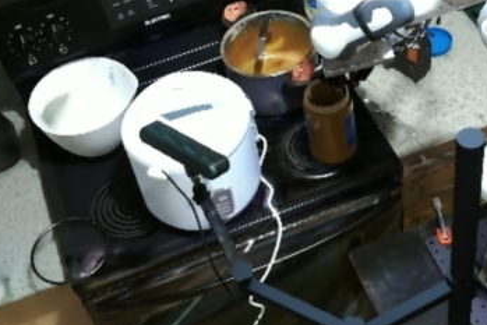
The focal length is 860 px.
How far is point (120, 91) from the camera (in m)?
2.07
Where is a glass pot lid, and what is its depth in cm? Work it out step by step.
Pixel: (70, 251)
Edges: (42, 279), (98, 222)
Apparent size = sqrt((98 - 42)**2 + (279 - 222)**2) = 80 px
Actual size ~ 17.5 cm
Distance = focal length * actual size / apparent size = 860 * 17.5 / 80 = 188.1 cm
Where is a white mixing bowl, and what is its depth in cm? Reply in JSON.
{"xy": [98, 84], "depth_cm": 209.3}
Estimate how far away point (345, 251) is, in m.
2.03
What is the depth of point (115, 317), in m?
1.91
